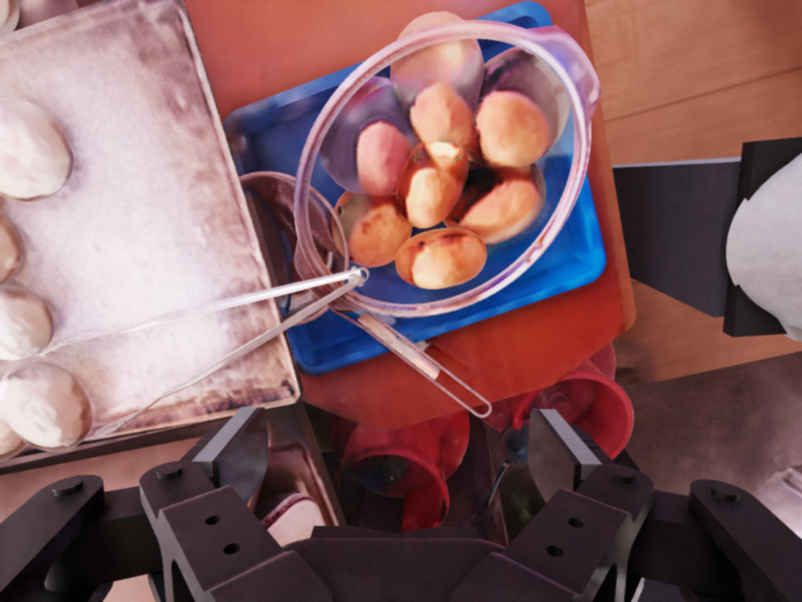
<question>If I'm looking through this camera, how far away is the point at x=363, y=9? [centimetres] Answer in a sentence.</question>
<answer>Seen from the camera, the point at x=363, y=9 lies at a depth of 44.3 centimetres.</answer>
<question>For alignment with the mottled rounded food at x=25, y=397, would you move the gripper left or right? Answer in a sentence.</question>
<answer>From the hand's current position, the mottled rounded food at x=25, y=397 is to the left.</answer>
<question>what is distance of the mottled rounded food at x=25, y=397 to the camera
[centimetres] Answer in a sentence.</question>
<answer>The distance between the lens and the mottled rounded food at x=25, y=397 is 41.0 centimetres.</answer>
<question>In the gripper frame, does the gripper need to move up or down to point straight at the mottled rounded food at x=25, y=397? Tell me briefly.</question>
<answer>The gripper should go down.</answer>
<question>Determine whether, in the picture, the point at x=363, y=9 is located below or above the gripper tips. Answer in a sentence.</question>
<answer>The point at x=363, y=9 appears above the gripper tips in the picture.</answer>
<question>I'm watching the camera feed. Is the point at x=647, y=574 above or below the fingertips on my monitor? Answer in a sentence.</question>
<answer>In the picture, the point at x=647, y=574 is below the fingertips.</answer>
